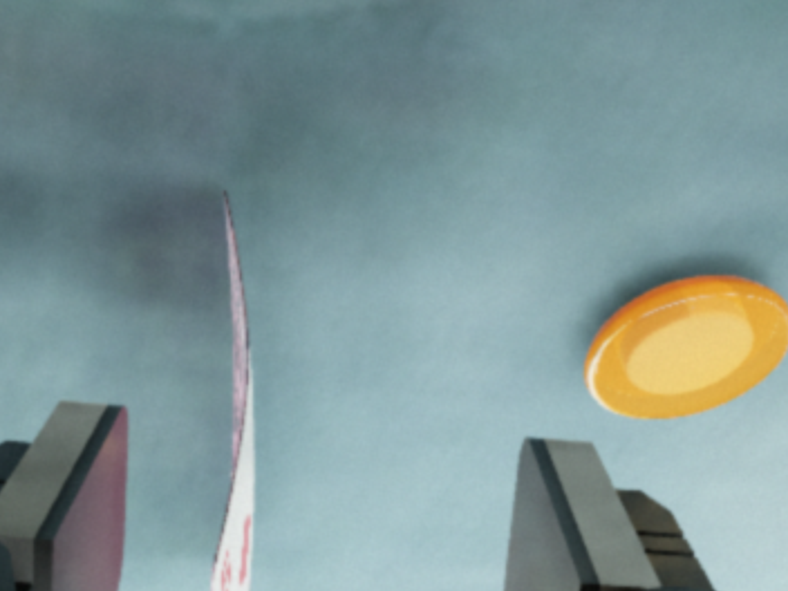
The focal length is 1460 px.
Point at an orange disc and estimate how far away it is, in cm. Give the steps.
Pixel: (715, 354)
Edges: (591, 394), (783, 299)
Span in pixels = √((783 − 591)² + (394 − 299)²) = 214 px
Physical span ≈ 2.9 cm
Depth = focal length × physical span / span in pixels = 1460 × 2.9 / 214 = 19.8 cm
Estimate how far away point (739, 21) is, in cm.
16.9
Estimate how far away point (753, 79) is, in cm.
17.6
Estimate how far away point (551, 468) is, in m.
0.14
